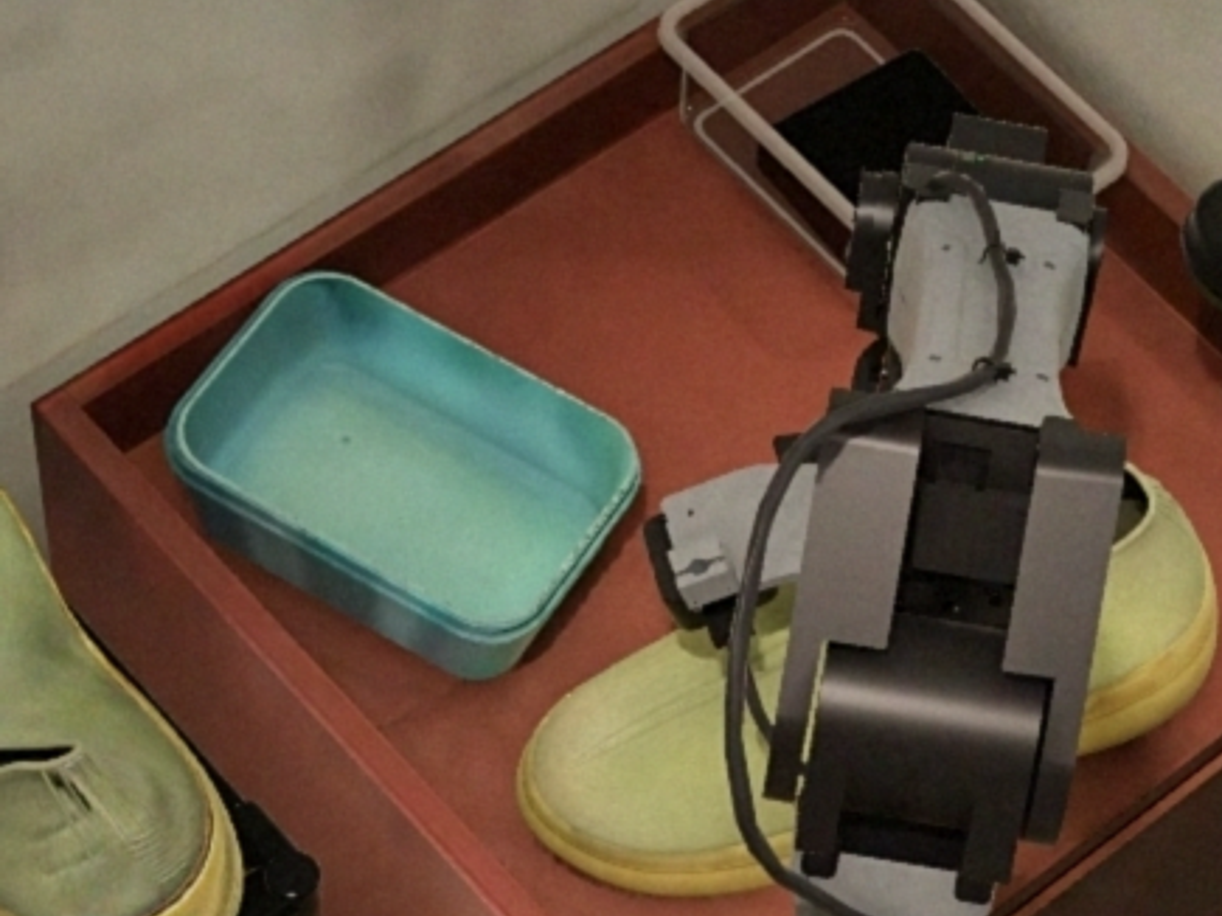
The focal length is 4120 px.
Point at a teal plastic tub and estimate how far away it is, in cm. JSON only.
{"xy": [405, 487], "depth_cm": 169.0}
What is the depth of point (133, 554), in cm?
164.1
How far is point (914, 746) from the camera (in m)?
1.219
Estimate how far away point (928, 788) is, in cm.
122.6
